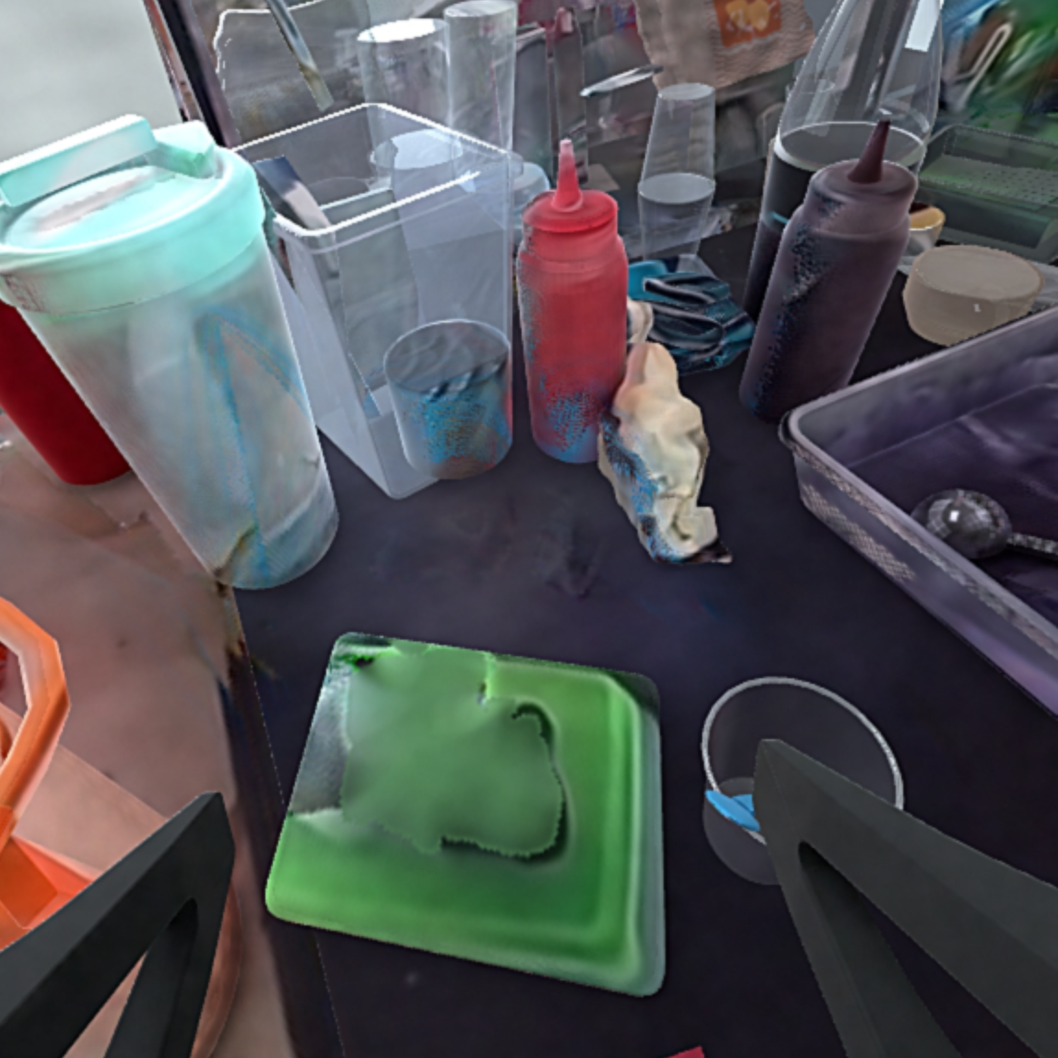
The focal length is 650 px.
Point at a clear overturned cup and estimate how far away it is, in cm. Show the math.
Location: (692, 170)
Edges: (647, 143), (713, 143)
Apparent span = 713 - 647 = 66 px
Physical span ~ 5.1 cm
Depth = focal length * physical span / apparent span = 650 * 5.1 / 66 = 50.2 cm
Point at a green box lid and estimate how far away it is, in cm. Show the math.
Location: (539, 878)
Edges: (300, 762), (661, 840)
Apparent span = sqrt((661 - 300)**2 + (840 - 762)**2) = 369 px
Physical span ~ 17.4 cm
Depth = focal length * physical span / apparent span = 650 * 17.4 / 369 = 30.7 cm
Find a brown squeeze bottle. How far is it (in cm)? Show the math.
Location: (841, 207)
Edges: (778, 248), (886, 295)
Apparent span = sqrt((886 - 778)**2 + (295 - 248)**2) = 118 px
Physical span ~ 6.8 cm
Depth = focal length * physical span / apparent span = 650 * 6.8 / 118 = 37.5 cm
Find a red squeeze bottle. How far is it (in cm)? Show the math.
Location: (594, 343)
Edges: (523, 348), (626, 348)
Apparent span = 626 - 523 = 103 px
Physical span ~ 6.3 cm
Depth = focal length * physical span / apparent span = 650 * 6.3 / 103 = 39.8 cm
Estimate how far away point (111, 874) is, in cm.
8.3
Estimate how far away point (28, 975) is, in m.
0.07
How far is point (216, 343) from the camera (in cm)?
29.4
